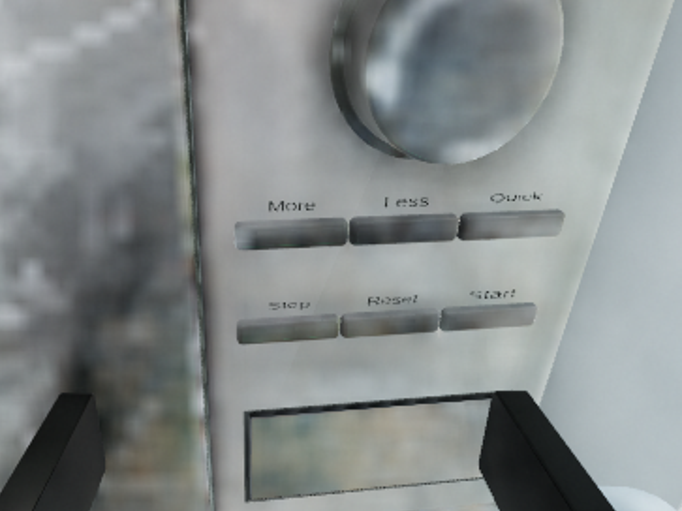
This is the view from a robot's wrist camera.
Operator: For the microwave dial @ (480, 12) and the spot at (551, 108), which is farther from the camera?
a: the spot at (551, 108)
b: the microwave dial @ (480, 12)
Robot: a
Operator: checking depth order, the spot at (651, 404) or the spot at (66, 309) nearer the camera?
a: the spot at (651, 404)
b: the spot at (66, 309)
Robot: b
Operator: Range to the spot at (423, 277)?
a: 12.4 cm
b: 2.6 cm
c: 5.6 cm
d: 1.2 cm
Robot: a
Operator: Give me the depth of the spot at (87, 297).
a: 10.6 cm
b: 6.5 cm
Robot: a
